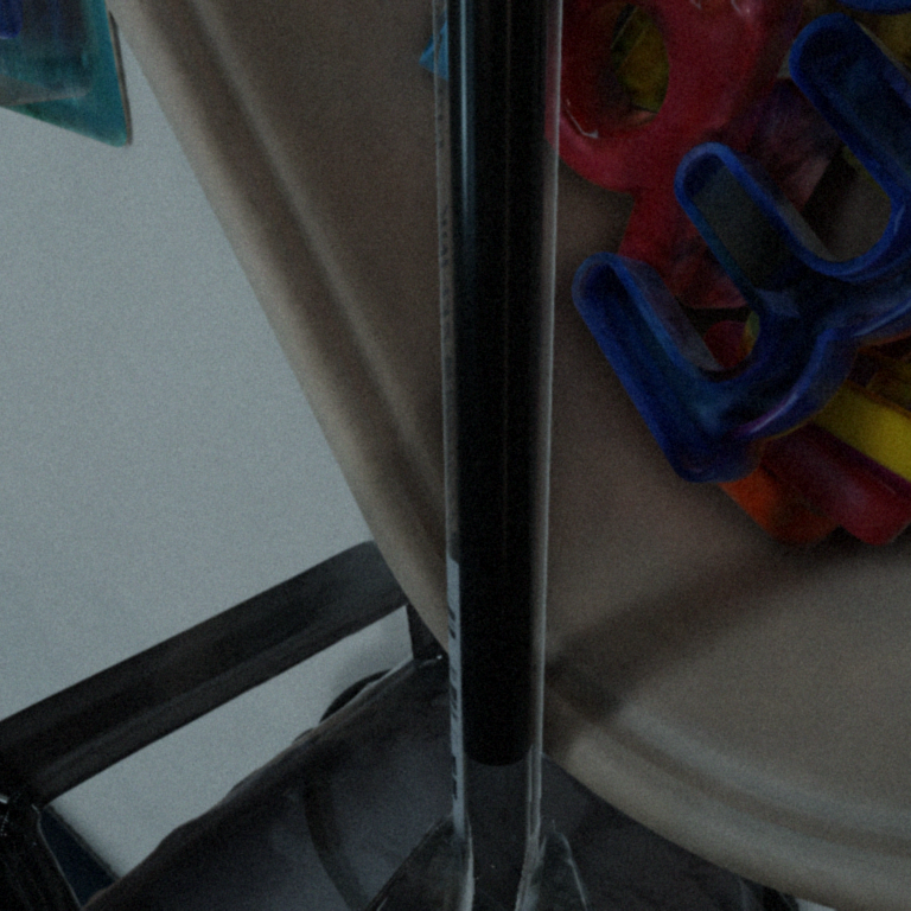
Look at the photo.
the blue letter seen at 753,215 horizontal side vs hand: Right
Own-frame vertical gripper shift toward the blue letter seen at 753,215: Up
forward reach from the gripper tips to the blue letter seen at 753,215: 15 mm
